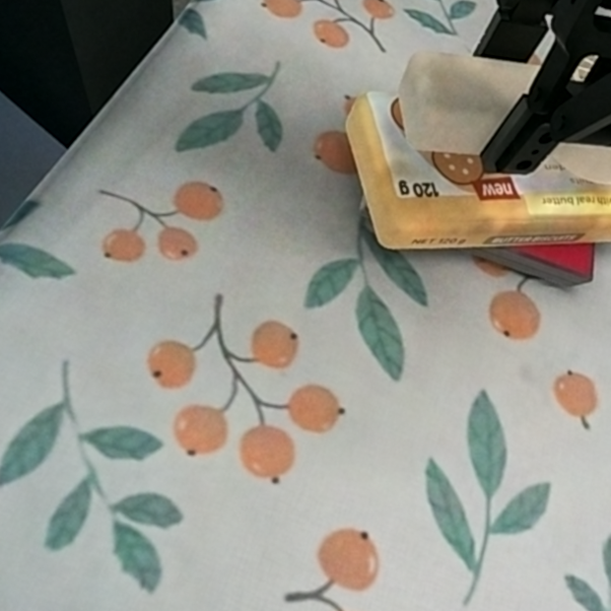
the white handheld fan at (464, 90) z distance from camera (inches) = 7.9
the red rectangular block at (562, 260) z distance from camera (inches) = 10.0
pixel (555, 124) z distance from camera (inches) = 6.5
pixel (469, 218) z distance from camera (inches) = 8.9
